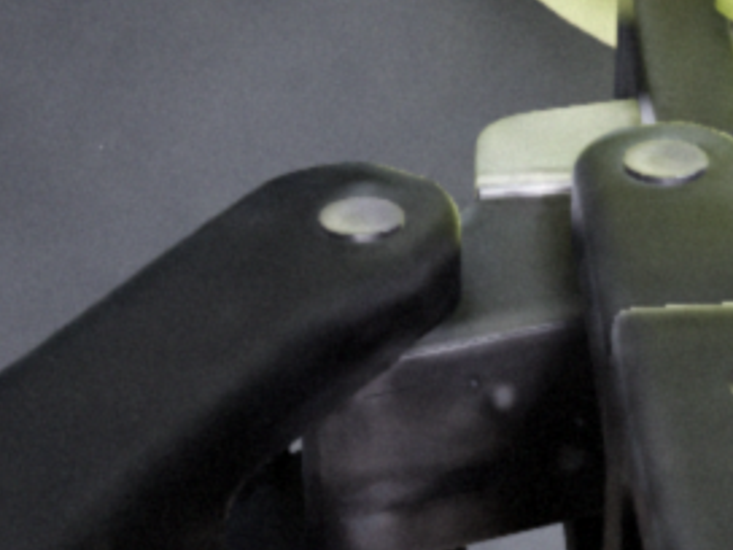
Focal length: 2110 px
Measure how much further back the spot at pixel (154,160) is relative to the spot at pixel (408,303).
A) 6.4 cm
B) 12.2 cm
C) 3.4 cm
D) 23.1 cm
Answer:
B
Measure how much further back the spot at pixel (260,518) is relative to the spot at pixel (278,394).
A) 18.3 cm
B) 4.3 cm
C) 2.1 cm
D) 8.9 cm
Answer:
C
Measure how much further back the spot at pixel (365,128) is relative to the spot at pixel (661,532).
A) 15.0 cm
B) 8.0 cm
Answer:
A
